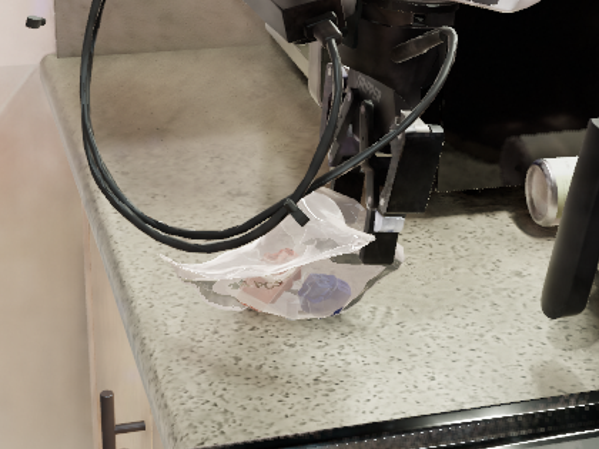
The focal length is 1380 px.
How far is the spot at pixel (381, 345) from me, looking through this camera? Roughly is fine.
Around 0.91 m.

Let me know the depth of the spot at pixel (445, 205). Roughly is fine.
Around 1.12 m.

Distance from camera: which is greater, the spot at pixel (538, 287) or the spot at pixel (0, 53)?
The spot at pixel (0, 53).

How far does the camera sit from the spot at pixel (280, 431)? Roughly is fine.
Around 0.81 m.

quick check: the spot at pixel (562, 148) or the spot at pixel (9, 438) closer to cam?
The spot at pixel (562, 148).

